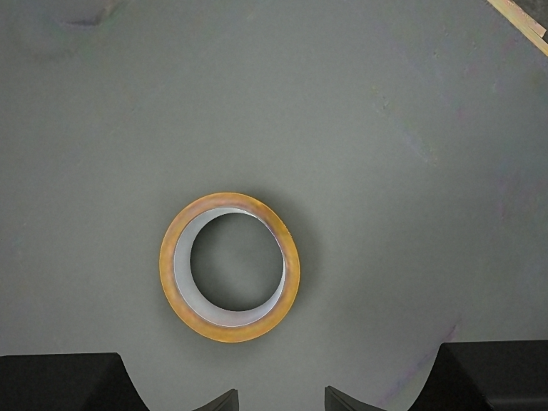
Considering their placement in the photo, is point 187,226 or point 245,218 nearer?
point 187,226

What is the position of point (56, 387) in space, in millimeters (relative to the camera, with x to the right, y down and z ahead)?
(-28, 23, 41)

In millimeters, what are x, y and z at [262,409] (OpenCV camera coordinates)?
(-9, 153, 243)

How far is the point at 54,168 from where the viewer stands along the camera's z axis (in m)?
0.26

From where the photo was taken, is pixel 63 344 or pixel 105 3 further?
pixel 105 3

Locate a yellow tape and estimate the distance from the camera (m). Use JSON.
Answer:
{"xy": [191, 313], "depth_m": 0.211}

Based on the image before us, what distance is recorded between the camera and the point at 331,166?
260 mm

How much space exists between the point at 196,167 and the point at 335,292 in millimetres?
148

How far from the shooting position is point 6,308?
25.3cm

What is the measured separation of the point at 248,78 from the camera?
26.8 cm

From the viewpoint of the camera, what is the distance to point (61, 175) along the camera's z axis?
26.2 cm

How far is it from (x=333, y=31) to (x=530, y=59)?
16.3 centimetres

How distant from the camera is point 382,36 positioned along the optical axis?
270 millimetres

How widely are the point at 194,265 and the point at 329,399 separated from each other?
15.3 centimetres

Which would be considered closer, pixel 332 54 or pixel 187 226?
pixel 187 226

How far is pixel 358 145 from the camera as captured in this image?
0.857ft

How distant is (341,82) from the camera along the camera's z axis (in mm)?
266

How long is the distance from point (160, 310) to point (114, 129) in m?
0.15
